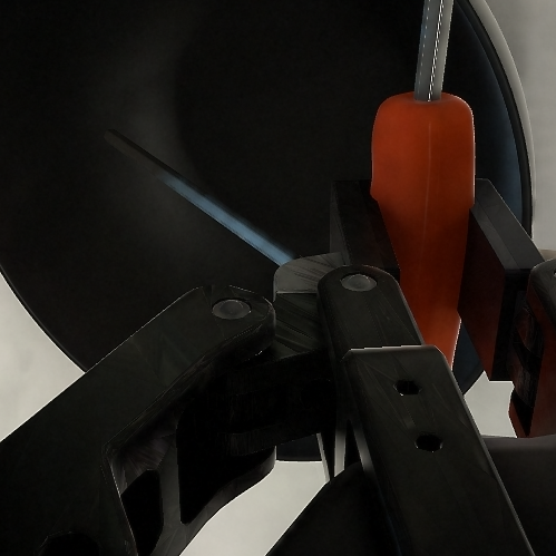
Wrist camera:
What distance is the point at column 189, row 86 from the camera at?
283 millimeters
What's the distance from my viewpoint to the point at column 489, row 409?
293 millimeters
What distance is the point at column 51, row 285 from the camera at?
278 millimeters
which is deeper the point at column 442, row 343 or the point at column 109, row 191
The point at column 109, row 191
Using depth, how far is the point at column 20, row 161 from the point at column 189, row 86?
60 millimeters
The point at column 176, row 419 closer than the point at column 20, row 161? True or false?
True
